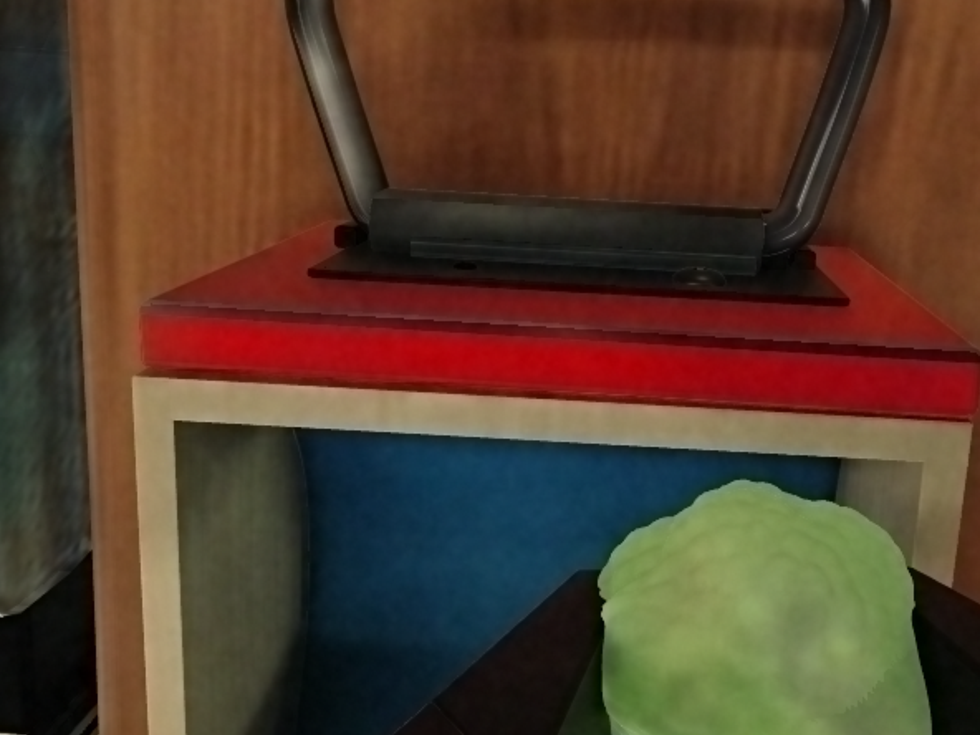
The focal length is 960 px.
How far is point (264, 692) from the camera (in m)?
0.168
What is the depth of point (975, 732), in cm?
7.8
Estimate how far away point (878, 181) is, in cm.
20.7
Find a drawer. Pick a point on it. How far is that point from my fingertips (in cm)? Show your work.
Where the fingertips would meet: at (722, 614), depth: about 10.7 cm
Drawer: at (389, 340), depth: about 12.7 cm
Forward = object depth - fingertip depth = 12.7 - 10.7 = 2.0 cm
Right of the fingertips: about -4.2 cm
Down from the fingertips: about -3.0 cm
Total distance = sqrt(forward^2 + right^2 + down^2) = sqrt(2.0^2 + (-4.2)^2 + (-3.0)^2) = 5.5 cm
